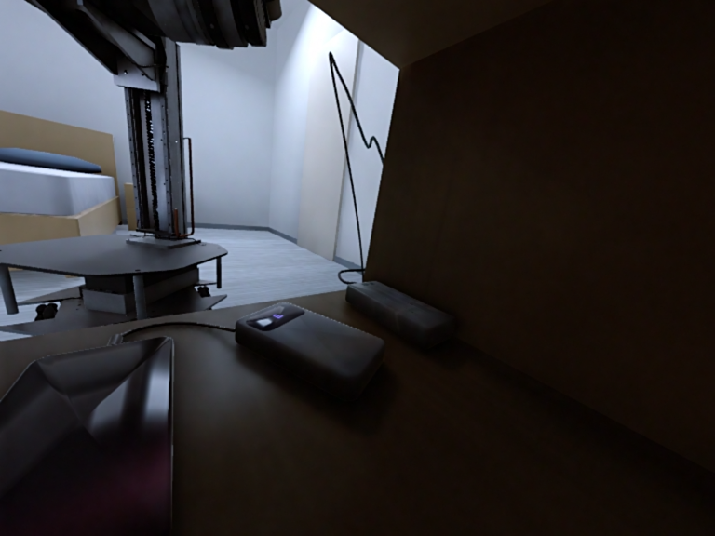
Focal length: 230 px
* **dist the large power bank at (374, 296) to the surface at (553, 414) (millimetres):** 204
* **camera distance the surface at (156, 277) minus the large power bank at (374, 296) (millimetres):** 549
* **more remote of the charger at (330, 354) and the long cable at (371, 139):** long cable
* **straight-line distance the charger at (330, 354) to the long cable at (371, 139) (millimetres):** 375
* **camera range to the surface at (551, 154) (millimetres):** 217
